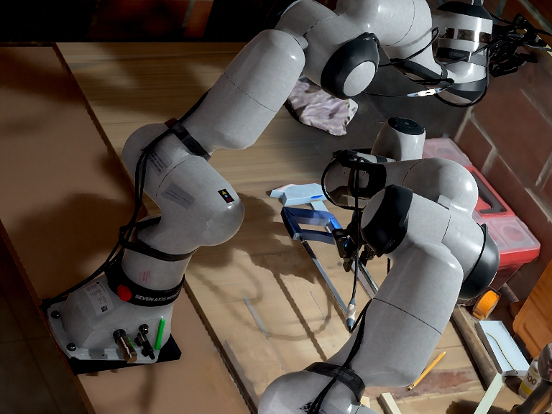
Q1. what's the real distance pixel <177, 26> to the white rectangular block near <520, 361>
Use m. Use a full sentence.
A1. Between pixel <177, 26> and the white rectangular block near <520, 361>, the distance is 1.78 m.

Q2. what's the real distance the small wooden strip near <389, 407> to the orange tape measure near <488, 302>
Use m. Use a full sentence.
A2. Between the small wooden strip near <389, 407> and the orange tape measure near <488, 302>, the distance is 0.40 m.

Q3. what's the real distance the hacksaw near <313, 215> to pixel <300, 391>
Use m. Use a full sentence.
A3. Between the hacksaw near <313, 215> and pixel <300, 391>, the distance is 0.87 m.

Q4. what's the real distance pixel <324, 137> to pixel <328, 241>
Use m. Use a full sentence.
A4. Between pixel <324, 137> and pixel <328, 241>, the distance is 0.50 m.

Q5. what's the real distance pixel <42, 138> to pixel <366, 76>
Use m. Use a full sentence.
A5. Between pixel <42, 138> and pixel <366, 76>, the distance is 0.88 m.

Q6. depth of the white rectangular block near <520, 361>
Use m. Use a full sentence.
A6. The camera depth at the white rectangular block near <520, 361> is 2.69 m.

